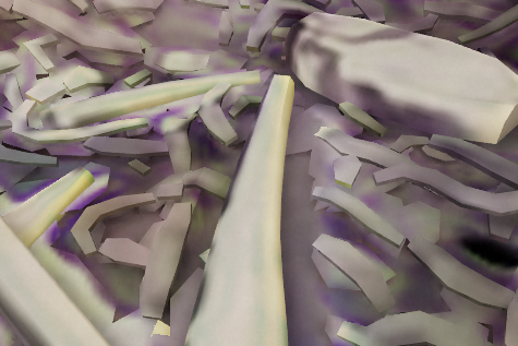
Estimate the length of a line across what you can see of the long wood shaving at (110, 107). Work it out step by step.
Real size ~ 6.5 cm
Edges: (12, 129), (259, 75)
Size in pixels = sqrt((259 - 12)**2 + (129 - 75)**2) = 253 px
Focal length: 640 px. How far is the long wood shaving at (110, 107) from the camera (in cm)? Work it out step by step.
Distance from the camera = focal length * real size / size in pixels = 640 * 6.5 / 253 = 16.4 cm
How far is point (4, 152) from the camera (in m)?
0.151
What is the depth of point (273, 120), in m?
0.151
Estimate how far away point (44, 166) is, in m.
0.152
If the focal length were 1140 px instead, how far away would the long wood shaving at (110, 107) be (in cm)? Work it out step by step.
Distance from the camera = focal length * real size / size in pixels = 1140 * 6.5 / 253 = 29.3 cm
